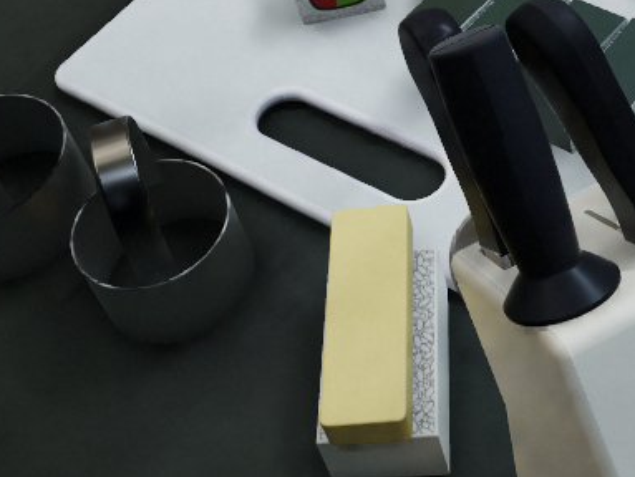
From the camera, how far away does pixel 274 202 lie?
43.7cm

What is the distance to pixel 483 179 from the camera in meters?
0.220

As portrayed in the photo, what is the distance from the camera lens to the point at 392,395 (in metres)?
0.331

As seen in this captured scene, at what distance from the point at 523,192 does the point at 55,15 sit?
36.5 cm

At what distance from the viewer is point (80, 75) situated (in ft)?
1.616

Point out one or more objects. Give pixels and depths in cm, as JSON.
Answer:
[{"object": "toy sharpening steel", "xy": [559, 280], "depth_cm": 22.4}, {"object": "toy kitchen knife", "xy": [622, 163], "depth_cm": 22.4}, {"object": "round metal container", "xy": [40, 221], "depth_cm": 42.9}]

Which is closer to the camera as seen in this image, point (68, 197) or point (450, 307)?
point (450, 307)

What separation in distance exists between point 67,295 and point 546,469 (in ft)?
0.702

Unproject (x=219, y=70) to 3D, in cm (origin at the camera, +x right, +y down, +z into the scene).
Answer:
(-3.9, -6.8, 47.6)

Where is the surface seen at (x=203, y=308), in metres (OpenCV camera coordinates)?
(-0.038, 0.023, 0.399)

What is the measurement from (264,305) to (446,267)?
0.065 metres

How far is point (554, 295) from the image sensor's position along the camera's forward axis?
0.223 m

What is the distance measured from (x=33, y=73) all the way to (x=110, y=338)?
152mm

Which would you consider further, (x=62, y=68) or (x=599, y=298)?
(x=62, y=68)

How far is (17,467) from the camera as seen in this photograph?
39.2cm

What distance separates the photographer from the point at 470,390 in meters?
0.372

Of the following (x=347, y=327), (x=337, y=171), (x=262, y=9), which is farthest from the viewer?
(x=262, y=9)

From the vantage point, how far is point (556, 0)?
22.1cm
